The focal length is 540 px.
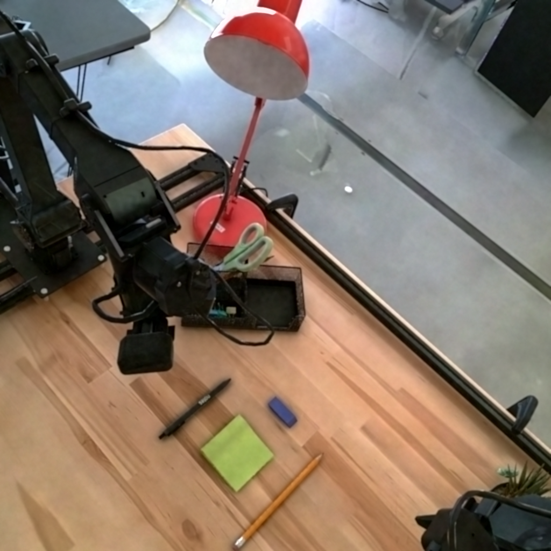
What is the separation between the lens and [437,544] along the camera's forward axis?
48.6 cm

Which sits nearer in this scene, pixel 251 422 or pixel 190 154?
pixel 251 422

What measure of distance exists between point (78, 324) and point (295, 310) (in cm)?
36.4

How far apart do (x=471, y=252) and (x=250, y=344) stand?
6.153 feet

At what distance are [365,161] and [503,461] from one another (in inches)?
70.37

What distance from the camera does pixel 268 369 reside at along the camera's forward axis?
0.882 meters

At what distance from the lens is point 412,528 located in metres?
0.786

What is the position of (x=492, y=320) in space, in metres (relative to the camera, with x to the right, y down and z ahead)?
(0.845, 0.175, 2.089)

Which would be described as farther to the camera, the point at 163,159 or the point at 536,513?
the point at 163,159

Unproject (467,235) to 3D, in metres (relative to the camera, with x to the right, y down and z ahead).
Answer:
(0.832, -0.171, 2.322)

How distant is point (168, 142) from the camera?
1127 mm

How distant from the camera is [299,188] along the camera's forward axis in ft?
7.485

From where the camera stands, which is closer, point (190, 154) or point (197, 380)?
point (197, 380)

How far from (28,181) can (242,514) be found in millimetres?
543

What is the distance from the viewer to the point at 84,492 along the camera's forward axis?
2.387 feet

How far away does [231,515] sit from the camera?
0.748 meters

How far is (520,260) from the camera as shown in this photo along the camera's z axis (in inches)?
90.68
